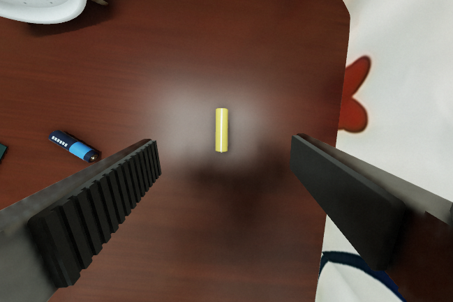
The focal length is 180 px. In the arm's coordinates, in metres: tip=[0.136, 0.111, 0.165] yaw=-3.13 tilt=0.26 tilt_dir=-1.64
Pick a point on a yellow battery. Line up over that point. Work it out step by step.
Yellow battery: pixel (219, 139)
Spot straight below the gripper: (225, 143)
Error right in the image ≈ -0.006 m
Error up in the image ≈ 0.005 m
Image right, in the arm's axes = (cos(yaw), sin(yaw)) = (cos(-3.13), sin(-3.13)) = (-1.000, -0.012)
Image up, in the arm's axes = (-sin(yaw), cos(yaw)) = (0.012, -1.000)
Move = error right × image right + error up × image up = -0.006 × (-1.000, -0.012) + 0.005 × (0.012, -1.000) = (0.006, -0.005) m
Goal = tip + move = (0.136, 0.111) + (0.006, -0.005) = (0.142, 0.106) m
Distance to move = √(0.006² + (-0.005)²) = 0.008 m
Lined up before the move (within 0.02 m)? 0.008 < 0.02, so yes
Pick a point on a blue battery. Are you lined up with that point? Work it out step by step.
Blue battery: pixel (68, 143)
Spot straight below the gripper: (225, 143)
Error right in the image ≈ -0.168 m
Error up in the image ≈ 0.007 m
Image right, in the arm's axes = (cos(yaw), sin(yaw)) = (cos(-3.13), sin(-3.13)) = (-1.000, -0.012)
Image up, in the arm's axes = (-sin(yaw), cos(yaw)) = (0.012, -1.000)
Move = error right × image right + error up × image up = -0.168 × (-1.000, -0.012) + 0.007 × (0.012, -1.000) = (0.168, -0.005) m
Goal = tip + move = (0.136, 0.111) + (0.168, -0.005) = (0.304, 0.106) m
Distance to move = √(0.168² + (-0.005)²) = 0.168 m
Lined up (within 0.02 m)? 0.168 ≥ 0.02, so no
